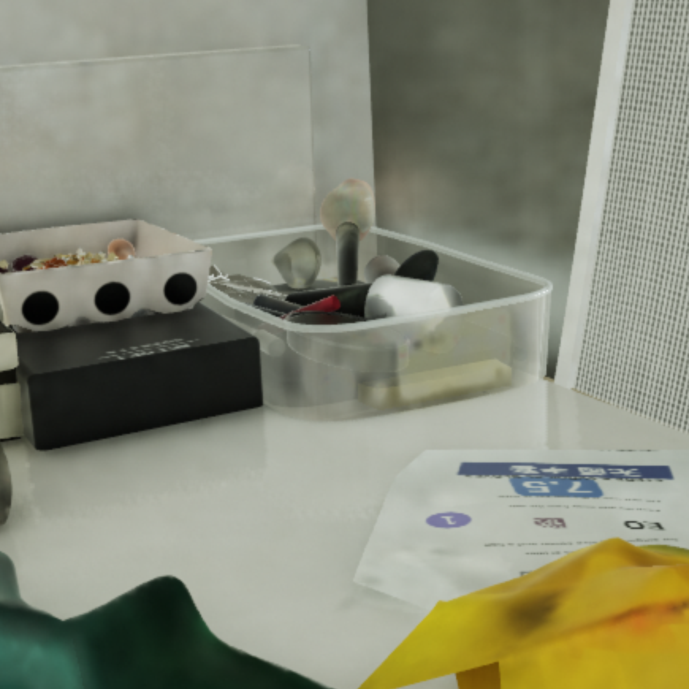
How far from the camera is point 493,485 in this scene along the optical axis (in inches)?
19.08

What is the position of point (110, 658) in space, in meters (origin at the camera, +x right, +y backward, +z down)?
(-0.060, -0.318, 0.081)

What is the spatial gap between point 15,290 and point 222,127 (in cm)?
21.2

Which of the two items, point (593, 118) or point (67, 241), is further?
point (67, 241)

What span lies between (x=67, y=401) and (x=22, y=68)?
22.5 centimetres

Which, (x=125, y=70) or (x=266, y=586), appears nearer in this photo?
(x=266, y=586)

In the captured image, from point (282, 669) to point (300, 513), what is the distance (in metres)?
0.143

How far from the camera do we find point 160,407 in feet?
1.871

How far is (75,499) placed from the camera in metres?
0.495

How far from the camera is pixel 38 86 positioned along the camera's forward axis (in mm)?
687

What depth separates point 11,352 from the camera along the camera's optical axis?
1.788ft

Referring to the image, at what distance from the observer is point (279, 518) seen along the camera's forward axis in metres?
0.472

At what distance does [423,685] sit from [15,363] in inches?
10.58

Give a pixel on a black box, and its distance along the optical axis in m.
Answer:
(184, 354), 0.571 m

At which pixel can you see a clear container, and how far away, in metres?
[485, 350], 0.600 metres

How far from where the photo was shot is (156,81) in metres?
0.721

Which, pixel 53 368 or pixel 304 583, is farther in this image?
pixel 53 368

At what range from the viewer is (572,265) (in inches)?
23.70

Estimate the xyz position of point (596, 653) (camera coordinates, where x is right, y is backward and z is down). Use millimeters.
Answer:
(58, -290, 72)
